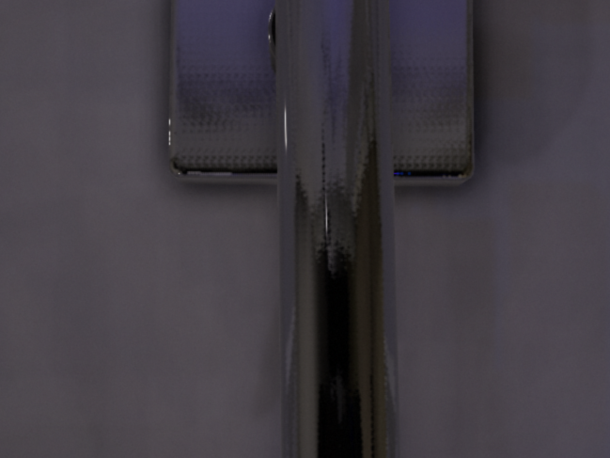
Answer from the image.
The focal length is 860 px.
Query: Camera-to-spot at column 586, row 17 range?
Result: 19.3 centimetres
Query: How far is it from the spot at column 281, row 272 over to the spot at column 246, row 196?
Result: 6.4 centimetres
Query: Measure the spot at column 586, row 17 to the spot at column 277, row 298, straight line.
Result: 9.3 centimetres
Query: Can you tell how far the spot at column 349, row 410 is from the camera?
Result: 12.0 centimetres
